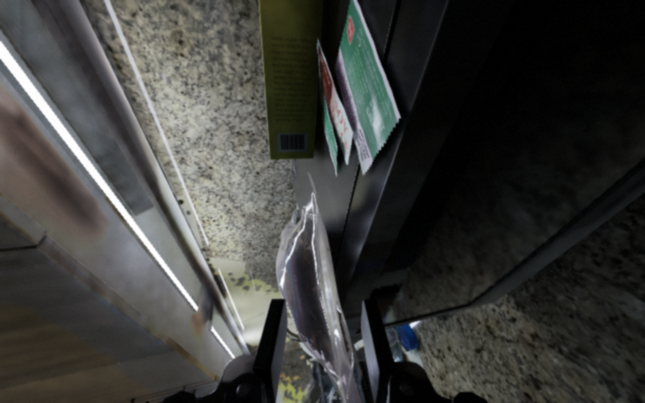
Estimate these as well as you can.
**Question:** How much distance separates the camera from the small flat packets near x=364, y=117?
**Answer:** 0.119 m

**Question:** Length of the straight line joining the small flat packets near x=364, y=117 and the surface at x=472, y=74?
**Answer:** 0.048 m

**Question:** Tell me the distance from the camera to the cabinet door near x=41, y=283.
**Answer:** 0.264 m

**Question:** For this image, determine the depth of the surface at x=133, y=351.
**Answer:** 0.452 m

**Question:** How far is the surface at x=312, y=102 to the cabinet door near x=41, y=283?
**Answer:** 0.375 m

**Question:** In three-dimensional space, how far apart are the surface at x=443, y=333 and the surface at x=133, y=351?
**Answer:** 0.649 m

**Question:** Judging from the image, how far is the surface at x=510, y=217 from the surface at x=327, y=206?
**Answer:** 0.147 m

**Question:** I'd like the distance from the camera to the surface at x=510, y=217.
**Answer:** 0.170 m

